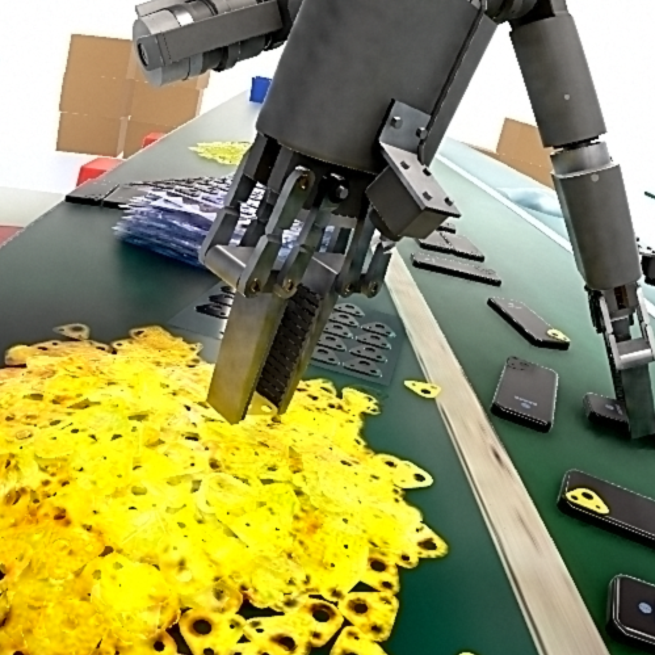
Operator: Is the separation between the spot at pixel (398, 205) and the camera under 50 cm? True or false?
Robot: True.
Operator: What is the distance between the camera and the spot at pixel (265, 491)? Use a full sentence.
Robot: The photo places the spot at pixel (265, 491) at a depth of 29.3 cm.
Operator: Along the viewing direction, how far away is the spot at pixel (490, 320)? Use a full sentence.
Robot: In this image, the depth of the spot at pixel (490, 320) is roughly 65.0 cm.
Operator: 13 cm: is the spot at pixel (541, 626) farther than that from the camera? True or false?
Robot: True.
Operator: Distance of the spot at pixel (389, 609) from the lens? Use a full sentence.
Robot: The estimated depth of the spot at pixel (389, 609) from the camera is 25.6 cm.
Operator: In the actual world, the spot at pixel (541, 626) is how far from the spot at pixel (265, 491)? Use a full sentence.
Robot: From the spot at pixel (541, 626) to the spot at pixel (265, 491) it is 14.2 cm.
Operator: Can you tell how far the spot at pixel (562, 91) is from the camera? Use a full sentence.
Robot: The spot at pixel (562, 91) appears at a camera distance of 39.3 cm.
